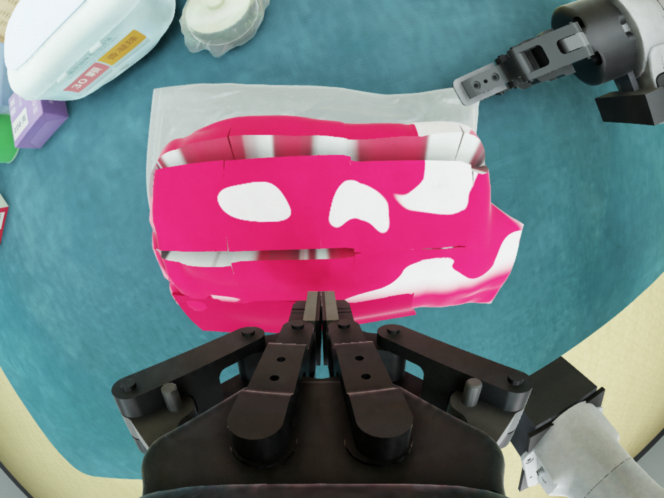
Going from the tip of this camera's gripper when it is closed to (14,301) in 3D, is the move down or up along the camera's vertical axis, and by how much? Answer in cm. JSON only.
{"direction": "down", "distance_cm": 4.9}

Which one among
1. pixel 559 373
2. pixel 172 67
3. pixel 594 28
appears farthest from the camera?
pixel 559 373

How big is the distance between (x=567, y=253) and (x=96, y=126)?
544 millimetres

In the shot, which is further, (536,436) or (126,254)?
(536,436)

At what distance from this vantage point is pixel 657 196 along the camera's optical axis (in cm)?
26.6

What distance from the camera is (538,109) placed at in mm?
244

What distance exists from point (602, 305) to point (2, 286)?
0.900 meters

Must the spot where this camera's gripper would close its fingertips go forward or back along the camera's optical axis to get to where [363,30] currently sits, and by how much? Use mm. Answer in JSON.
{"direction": "forward", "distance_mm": 77}

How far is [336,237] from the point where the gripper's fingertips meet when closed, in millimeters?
39

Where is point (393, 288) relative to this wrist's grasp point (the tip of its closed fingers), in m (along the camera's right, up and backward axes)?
(0.042, 0.009, -0.028)

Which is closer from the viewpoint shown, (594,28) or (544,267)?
(594,28)

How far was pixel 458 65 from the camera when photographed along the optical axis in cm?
23.5

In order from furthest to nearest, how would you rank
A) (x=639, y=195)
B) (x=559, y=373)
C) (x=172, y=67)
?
(x=559, y=373) → (x=639, y=195) → (x=172, y=67)

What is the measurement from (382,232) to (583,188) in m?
0.296

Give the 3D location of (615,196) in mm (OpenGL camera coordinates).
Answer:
(366, 67, -266)

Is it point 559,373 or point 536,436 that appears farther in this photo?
point 559,373

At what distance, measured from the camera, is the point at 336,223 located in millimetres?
151

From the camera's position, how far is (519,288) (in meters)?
0.286

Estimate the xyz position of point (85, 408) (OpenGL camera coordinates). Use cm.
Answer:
(-38.7, -25.1, -31.7)

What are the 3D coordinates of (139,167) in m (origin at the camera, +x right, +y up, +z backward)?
(-0.189, 0.080, -0.249)

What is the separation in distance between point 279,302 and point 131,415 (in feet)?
0.406

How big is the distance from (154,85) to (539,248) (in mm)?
434

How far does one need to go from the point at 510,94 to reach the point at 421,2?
12.8 cm

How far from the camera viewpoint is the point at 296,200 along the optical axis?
5.82 inches

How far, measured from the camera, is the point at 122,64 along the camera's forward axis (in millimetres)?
195

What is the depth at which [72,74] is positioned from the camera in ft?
0.504

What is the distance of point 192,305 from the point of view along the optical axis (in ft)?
0.622
